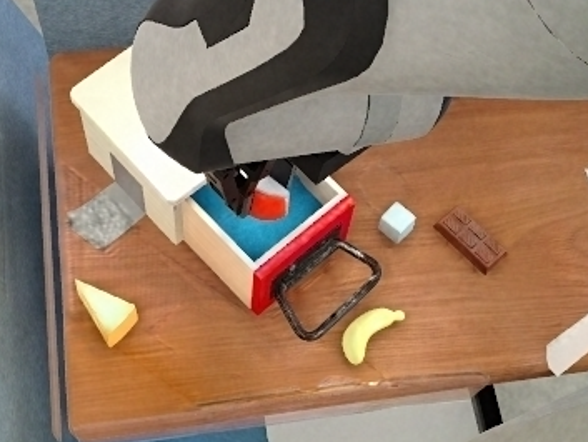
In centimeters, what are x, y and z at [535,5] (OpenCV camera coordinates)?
(7.0, -6.2, 28.0)

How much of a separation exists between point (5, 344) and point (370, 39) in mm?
655

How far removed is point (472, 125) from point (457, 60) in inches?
26.70

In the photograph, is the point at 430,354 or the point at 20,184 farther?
the point at 20,184

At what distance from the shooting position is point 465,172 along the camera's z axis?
3.145ft

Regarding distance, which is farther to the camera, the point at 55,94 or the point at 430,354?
the point at 55,94

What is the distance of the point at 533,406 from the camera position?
155.0 cm

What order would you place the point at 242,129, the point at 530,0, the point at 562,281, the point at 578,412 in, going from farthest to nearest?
the point at 562,281 → the point at 242,129 → the point at 578,412 → the point at 530,0

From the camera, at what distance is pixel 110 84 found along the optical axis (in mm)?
854

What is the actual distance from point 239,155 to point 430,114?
107 mm

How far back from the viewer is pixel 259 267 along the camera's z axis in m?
0.802

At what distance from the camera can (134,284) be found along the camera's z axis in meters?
0.878

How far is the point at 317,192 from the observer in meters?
0.872

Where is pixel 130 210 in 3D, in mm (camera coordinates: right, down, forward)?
(-156, -10, 912)

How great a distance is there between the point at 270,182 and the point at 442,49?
1.623 feet

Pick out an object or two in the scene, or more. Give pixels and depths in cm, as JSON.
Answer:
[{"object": "yellow banana", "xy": [370, 322], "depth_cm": 85.5}, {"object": "brown chocolate bar", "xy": [473, 237], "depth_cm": 91.3}, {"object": "red drawer", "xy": [298, 249], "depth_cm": 81.4}, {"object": "yellow cheese wedge", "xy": [112, 321], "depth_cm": 82.4}, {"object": "light blue cube", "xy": [398, 224], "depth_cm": 90.1}]

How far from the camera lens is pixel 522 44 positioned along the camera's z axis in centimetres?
29.7

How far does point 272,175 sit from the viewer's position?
818 millimetres
